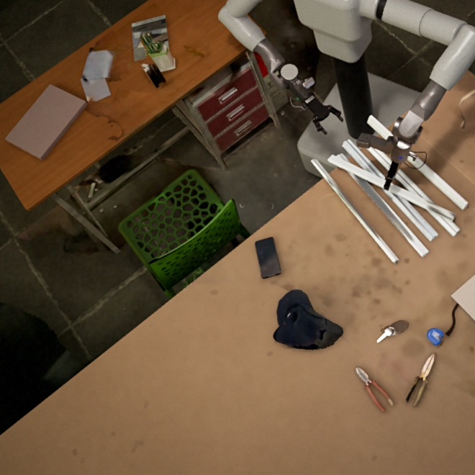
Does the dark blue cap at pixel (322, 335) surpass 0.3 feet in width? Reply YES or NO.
YES

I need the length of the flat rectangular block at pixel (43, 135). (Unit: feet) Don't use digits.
One foot

